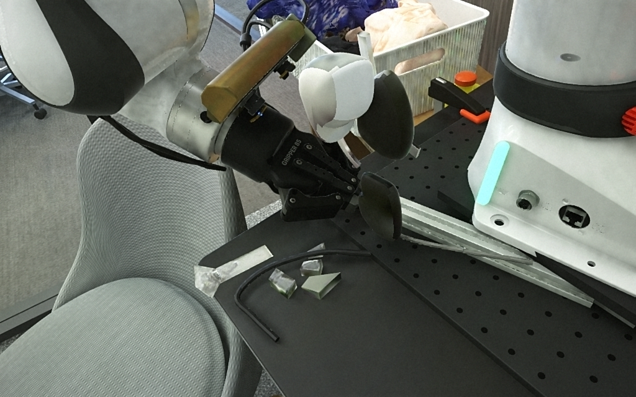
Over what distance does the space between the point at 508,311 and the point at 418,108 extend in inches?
19.68

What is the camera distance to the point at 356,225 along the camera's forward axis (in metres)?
0.453

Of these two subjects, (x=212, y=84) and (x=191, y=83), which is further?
(x=191, y=83)

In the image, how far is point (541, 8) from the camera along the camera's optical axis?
28.4 centimetres

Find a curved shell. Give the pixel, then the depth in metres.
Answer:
(345,78), 0.232 metres

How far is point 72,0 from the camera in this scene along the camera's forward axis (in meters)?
0.262

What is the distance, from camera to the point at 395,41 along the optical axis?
28.67 inches

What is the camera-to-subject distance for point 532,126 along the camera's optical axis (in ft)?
1.090

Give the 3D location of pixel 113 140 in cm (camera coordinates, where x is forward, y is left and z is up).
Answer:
(73.5, 36.2, 10.3)

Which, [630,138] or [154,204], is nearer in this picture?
[630,138]

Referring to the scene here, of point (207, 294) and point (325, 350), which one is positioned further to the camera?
point (207, 294)

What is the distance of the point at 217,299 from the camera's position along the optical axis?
0.420 meters

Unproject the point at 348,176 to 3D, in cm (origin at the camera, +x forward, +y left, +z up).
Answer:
(42.8, -3.2, 2.3)

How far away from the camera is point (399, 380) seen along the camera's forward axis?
33.7 centimetres

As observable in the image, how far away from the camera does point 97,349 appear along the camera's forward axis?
0.708m

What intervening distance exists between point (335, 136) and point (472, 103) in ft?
1.099

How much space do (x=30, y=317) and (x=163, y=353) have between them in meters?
1.019

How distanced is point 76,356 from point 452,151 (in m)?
0.694
